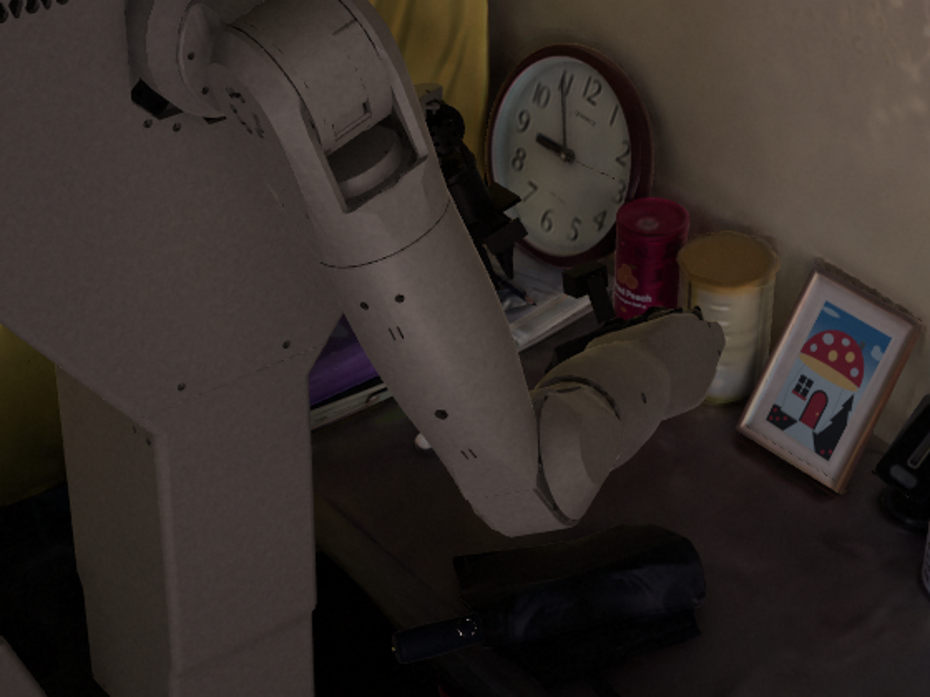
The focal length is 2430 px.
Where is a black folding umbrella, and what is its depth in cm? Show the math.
Position in the image: (592, 594)
Endpoints: (395, 653), (705, 593)
Size in the image = sqrt((705 - 395)^2 + (653 - 593)^2) = 316 px
Physical size: about 31.0 cm
Depth = focal length * physical size / size in the image = 2430 * 31.0 / 316 = 238.4 cm
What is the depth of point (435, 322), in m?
1.843
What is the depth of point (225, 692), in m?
2.242
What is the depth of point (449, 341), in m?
1.854
